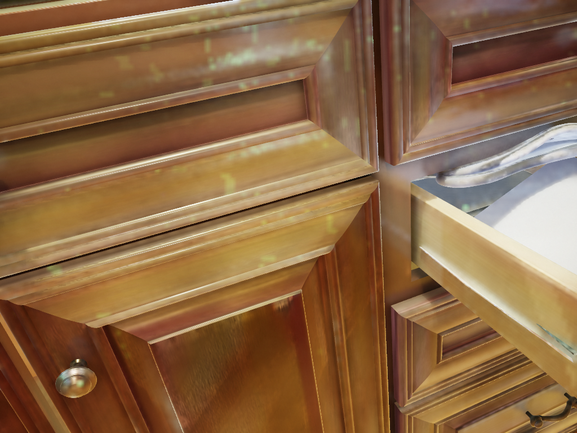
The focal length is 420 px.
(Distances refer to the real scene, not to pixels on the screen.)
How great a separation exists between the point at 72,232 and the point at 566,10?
0.463 metres

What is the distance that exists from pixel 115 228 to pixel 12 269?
0.076 metres

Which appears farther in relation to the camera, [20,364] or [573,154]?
[573,154]

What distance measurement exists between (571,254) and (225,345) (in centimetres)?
32.2

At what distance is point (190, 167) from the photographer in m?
0.321

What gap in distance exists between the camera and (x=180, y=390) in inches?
15.92

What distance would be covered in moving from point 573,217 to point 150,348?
407 mm

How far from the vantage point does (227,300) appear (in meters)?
0.390

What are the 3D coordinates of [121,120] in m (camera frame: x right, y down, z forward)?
(-0.119, -0.068, 0.301)

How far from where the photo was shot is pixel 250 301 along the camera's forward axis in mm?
396

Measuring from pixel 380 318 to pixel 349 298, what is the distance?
0.181ft

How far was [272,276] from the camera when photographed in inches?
15.69

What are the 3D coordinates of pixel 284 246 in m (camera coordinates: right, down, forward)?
(-0.003, 0.027, 0.378)

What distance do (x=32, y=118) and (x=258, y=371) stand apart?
303 mm

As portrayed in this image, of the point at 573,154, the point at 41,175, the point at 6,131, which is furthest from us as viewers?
the point at 573,154

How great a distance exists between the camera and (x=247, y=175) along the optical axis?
34.0 cm

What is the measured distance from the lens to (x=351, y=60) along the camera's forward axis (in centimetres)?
33.2

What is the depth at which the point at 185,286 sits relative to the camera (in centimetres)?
36.0

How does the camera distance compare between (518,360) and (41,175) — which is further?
(518,360)

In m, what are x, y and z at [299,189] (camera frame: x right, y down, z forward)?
(0.009, -0.023, 0.360)

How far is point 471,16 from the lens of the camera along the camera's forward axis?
35.1 centimetres

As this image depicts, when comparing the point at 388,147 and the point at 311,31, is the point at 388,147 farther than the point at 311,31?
Yes

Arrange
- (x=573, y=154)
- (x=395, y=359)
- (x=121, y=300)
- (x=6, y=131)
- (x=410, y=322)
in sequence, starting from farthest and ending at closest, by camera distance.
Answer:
(x=395, y=359), (x=410, y=322), (x=573, y=154), (x=121, y=300), (x=6, y=131)
